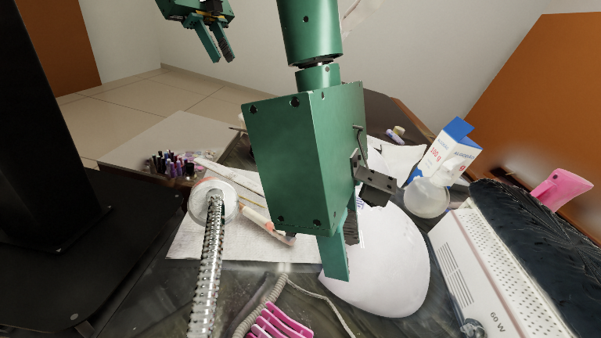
Which has the lower depth value, the clear spray bottle located at 426,191 or the small gooseneck lamp located at 214,209?
a: the small gooseneck lamp
b: the clear spray bottle
a
Is the spot at 12,187 in excess of 30 in from the lens?
a: No
b: Yes
a
distance from the small gooseneck lamp located at 214,209 to the pink brush holder rack located at 275,321?
a: 12 in
b: 4 in
c: 6 in
d: 8 in
d
Which is at a greater distance from the camera, the spot at 501,211 or the pink brush holder rack located at 275,321?
a: the spot at 501,211
b: the pink brush holder rack located at 275,321
a
